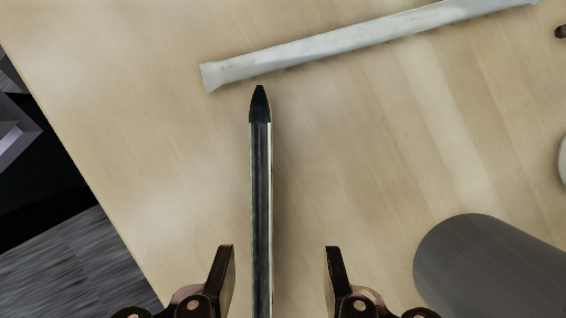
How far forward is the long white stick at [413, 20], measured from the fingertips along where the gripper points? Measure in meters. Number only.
0.113
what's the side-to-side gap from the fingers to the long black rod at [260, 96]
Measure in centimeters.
left by 1.2
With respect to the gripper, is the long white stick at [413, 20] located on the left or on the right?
right
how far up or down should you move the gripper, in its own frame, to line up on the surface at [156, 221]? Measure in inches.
down by 1.3
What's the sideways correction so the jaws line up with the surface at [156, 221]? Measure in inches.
left by 4.0
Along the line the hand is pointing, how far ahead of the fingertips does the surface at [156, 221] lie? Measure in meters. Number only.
0.101
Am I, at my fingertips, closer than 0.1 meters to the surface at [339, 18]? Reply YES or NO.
NO
